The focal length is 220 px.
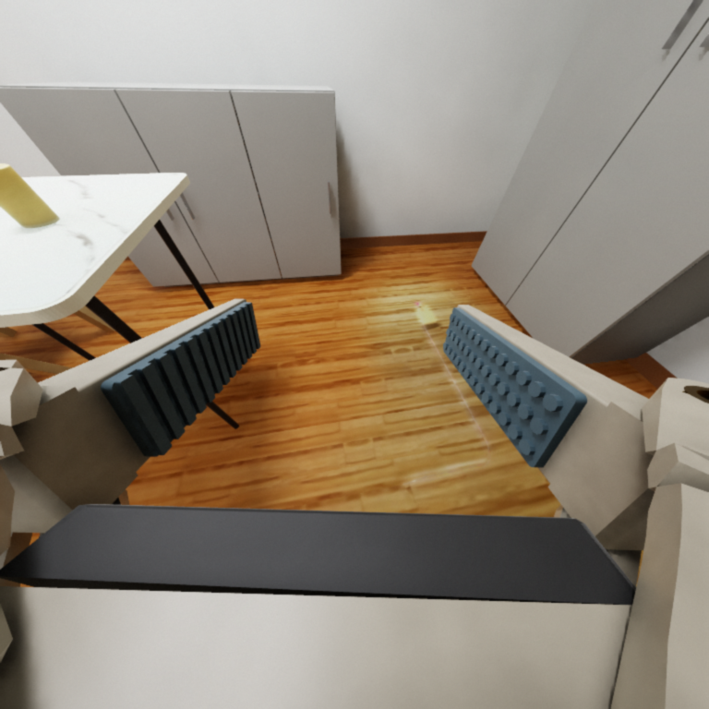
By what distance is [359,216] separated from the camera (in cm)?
164.6

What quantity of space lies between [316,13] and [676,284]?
1786 mm

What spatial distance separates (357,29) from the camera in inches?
40.15

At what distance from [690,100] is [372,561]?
1323mm

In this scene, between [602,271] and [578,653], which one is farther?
[602,271]

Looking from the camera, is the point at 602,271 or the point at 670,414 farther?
the point at 602,271

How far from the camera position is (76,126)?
845 millimetres

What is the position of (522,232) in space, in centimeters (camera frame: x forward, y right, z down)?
(116.1, 88.9, -64.9)

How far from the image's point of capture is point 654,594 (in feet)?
0.04

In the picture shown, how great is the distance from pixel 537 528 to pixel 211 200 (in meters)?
1.50

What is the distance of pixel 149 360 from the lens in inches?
1.74

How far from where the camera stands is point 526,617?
0.01m

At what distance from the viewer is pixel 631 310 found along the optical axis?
779mm

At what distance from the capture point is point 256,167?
3.310 feet

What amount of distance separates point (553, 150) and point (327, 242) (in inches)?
44.30

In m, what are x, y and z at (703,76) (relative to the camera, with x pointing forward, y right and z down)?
(0.586, 0.935, -0.745)

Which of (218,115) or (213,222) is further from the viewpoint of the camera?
(213,222)
